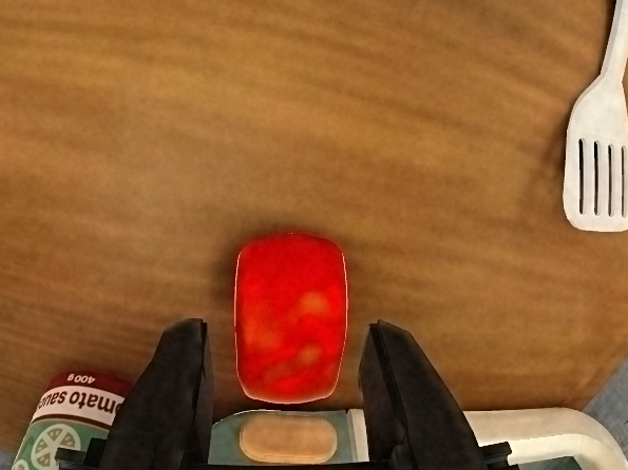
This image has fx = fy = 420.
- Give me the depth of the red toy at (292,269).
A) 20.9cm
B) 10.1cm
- B
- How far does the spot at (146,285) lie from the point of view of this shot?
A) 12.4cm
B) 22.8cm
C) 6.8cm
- A
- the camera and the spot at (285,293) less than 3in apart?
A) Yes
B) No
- B
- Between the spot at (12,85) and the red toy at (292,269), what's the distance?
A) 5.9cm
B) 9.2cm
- B
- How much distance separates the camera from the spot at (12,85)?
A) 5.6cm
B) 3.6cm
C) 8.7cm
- C
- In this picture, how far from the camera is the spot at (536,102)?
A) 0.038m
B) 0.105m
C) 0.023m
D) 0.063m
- B
